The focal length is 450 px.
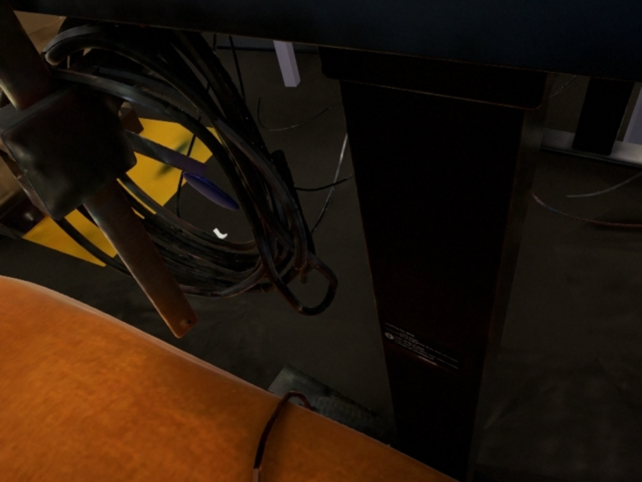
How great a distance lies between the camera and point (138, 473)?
34.3 centimetres

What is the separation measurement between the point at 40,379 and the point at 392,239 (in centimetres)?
36.9

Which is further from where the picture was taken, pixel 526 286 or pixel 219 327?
pixel 219 327

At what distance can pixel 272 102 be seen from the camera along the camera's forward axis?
1.583 meters

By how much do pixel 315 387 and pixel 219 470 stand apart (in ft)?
1.407

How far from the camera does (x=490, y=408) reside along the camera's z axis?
0.748 meters

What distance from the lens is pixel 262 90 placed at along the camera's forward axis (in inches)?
65.20

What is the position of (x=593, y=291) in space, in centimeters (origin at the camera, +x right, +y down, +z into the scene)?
(51.6, 9.6, 85.8)

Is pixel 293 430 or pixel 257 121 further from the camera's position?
pixel 257 121

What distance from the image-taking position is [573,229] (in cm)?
96.6

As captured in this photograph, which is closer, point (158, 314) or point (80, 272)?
point (158, 314)

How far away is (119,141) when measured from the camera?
202mm

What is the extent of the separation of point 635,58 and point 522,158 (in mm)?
131

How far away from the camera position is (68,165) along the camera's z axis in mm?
188

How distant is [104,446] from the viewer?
363mm

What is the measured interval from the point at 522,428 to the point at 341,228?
57.0 centimetres

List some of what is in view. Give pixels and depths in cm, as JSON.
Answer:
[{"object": "lamp cord", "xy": [271, 423], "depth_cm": 36.2}]

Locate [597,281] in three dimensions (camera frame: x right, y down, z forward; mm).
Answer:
(531, 78, 871)
